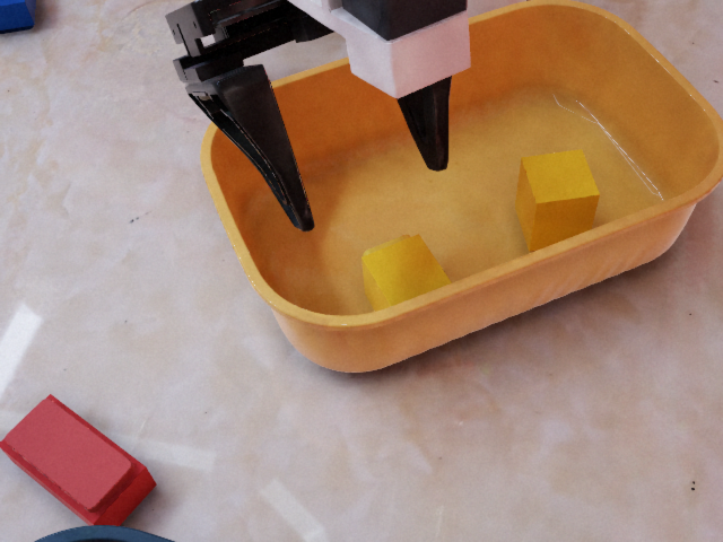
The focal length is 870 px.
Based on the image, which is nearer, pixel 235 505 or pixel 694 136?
pixel 235 505

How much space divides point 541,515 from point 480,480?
30 millimetres

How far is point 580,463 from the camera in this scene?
0.393 m

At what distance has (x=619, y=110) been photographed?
49.6cm

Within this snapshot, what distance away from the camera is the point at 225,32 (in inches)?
13.97

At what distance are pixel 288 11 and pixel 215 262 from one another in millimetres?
177

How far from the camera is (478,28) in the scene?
482 millimetres

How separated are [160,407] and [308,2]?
221 millimetres

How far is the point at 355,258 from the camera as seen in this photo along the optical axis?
0.466 m

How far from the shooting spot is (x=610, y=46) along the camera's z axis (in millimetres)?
483

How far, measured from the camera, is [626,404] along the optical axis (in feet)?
1.341

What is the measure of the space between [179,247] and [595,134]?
25.0 centimetres

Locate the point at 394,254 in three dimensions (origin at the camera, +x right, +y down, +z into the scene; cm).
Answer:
(1.6, -0.8, 42.5)

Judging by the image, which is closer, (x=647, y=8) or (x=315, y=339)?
(x=315, y=339)

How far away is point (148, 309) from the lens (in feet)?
1.499

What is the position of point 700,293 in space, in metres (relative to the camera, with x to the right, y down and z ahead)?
(0.174, 0.011, 0.444)

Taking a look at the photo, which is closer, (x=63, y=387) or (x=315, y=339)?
(x=315, y=339)
